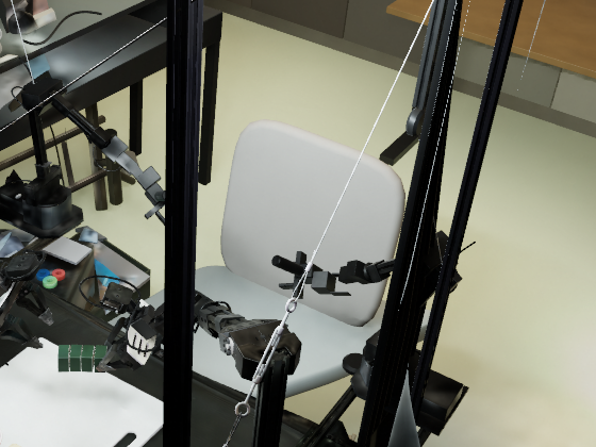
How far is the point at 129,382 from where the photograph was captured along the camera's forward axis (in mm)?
2018

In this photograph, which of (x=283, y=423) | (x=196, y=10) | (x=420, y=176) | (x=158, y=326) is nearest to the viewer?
(x=196, y=10)

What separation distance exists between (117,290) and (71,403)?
33.3 centimetres

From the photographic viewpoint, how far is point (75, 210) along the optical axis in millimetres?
2456

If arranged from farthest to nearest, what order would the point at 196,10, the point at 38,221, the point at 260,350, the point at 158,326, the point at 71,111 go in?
the point at 38,221 > the point at 71,111 > the point at 158,326 > the point at 260,350 > the point at 196,10

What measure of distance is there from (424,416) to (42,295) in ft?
2.624

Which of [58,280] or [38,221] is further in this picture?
[58,280]

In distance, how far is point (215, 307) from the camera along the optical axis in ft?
5.409

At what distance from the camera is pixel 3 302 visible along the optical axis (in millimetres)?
1724

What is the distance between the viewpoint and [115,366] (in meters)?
1.795

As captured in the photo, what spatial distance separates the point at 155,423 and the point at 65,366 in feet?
0.751

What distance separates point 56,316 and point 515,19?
49.61 inches

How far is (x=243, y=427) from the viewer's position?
1.952m

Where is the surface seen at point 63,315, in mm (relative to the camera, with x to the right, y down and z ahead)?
(-522, 205, 2166)

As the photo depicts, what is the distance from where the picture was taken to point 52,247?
2707 mm

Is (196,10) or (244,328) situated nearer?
(196,10)

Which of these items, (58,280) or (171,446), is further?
(58,280)

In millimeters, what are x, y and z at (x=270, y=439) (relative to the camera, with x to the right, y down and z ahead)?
(-43, 337, 1528)

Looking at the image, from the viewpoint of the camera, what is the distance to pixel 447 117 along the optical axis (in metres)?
1.600

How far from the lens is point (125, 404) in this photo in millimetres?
1957

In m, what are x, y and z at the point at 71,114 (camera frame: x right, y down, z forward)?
(-0.512, -0.247, 2.205)

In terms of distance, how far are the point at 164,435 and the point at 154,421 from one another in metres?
1.009

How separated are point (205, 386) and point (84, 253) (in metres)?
0.820
